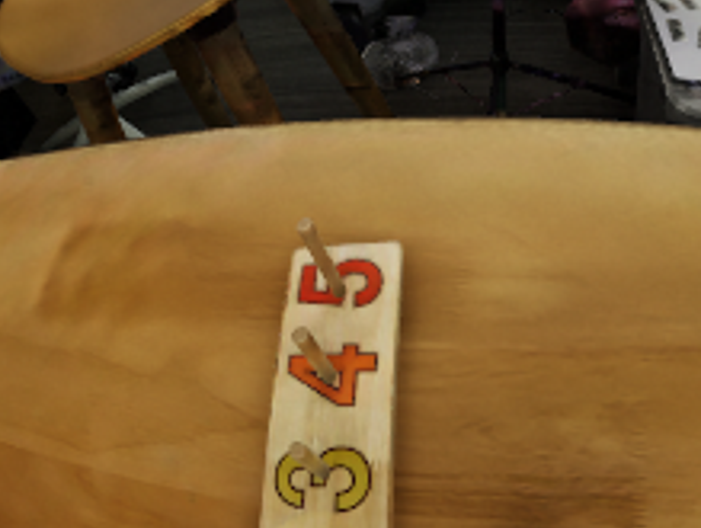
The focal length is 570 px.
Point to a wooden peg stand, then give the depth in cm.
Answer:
[347, 353], 24.4 cm

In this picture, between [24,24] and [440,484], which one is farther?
[24,24]

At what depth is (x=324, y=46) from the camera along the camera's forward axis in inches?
25.60

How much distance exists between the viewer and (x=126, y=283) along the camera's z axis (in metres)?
0.32

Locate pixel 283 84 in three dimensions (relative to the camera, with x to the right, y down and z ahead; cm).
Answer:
(-21.8, -53.8, 167.2)

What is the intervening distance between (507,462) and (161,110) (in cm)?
182.1

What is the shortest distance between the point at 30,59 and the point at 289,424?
0.45 meters

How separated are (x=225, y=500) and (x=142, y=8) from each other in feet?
1.37

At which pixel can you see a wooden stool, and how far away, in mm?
(164, 8), 430 mm

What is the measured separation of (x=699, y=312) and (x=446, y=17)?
166.2 cm

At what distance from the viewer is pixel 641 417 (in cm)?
20.4

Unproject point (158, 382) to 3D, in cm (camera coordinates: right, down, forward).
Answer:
(-10.1, 5.8, 27.9)

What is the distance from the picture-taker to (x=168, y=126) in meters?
1.73

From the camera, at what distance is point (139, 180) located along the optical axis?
368 millimetres

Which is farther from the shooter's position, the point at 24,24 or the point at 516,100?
the point at 516,100

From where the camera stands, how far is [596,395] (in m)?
0.21

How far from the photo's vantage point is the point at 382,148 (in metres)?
0.32

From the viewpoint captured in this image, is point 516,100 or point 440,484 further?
point 516,100

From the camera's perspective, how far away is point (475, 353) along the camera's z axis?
0.24 m
